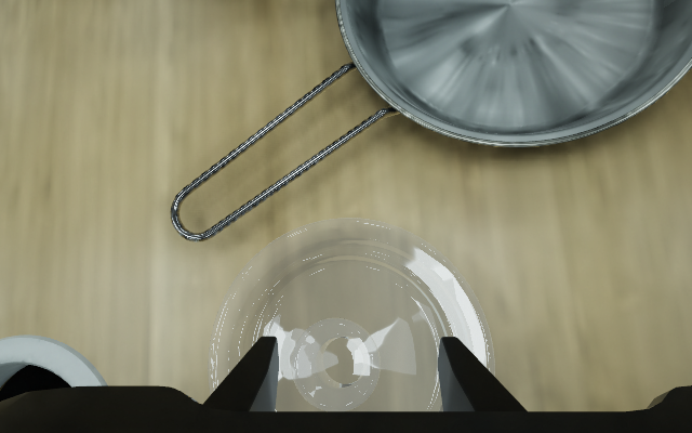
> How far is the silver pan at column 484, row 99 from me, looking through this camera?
17.8 cm
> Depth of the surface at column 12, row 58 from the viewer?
22.6 cm
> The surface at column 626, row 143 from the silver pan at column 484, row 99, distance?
4.9 cm
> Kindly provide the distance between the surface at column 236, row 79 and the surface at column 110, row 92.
5.7 cm
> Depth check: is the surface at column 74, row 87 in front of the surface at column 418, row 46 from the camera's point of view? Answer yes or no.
No
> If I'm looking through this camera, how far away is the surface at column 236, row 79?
20.1 cm
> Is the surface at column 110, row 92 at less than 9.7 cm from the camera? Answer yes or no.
No
